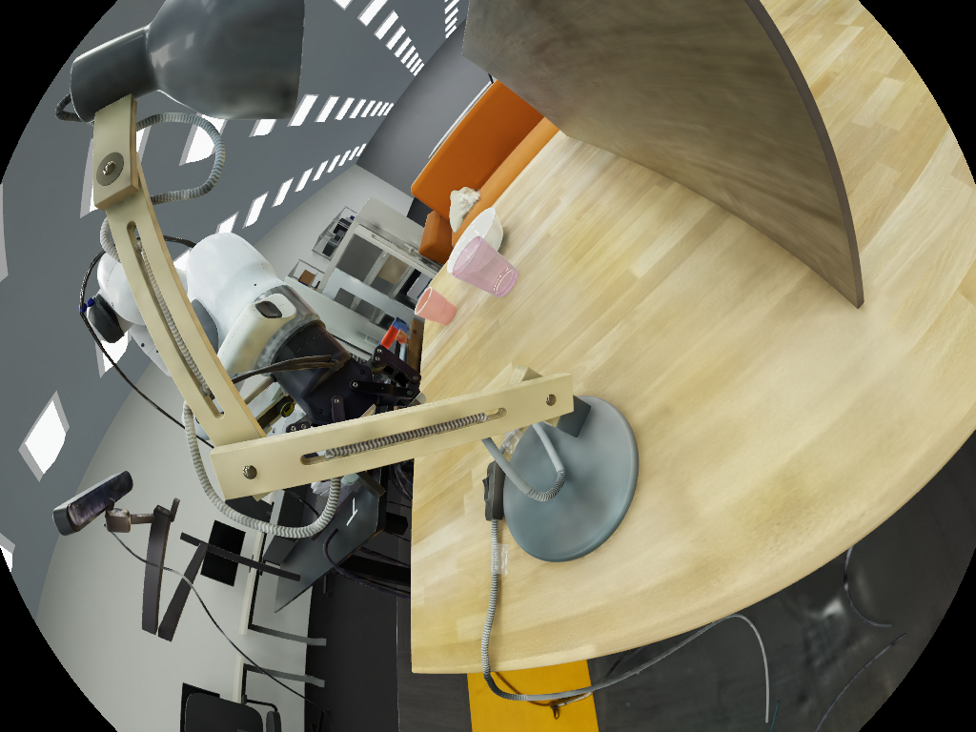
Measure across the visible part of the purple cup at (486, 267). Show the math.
True size ~ 6.4 cm
Edges: (477, 287), (496, 250)
Size in pixels = sqrt((496 - 477)**2 + (287 - 250)**2) = 42 px
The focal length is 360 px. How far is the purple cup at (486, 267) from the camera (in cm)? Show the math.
Distance from the camera = focal length * true size / size in pixels = 360 * 6.4 / 42 = 54.9 cm
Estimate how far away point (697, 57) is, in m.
0.10
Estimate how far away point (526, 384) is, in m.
0.25
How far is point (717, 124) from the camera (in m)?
0.14
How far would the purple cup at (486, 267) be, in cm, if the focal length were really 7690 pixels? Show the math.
Distance from the camera = focal length * true size / size in pixels = 7690 * 6.4 / 42 = 1171.8 cm
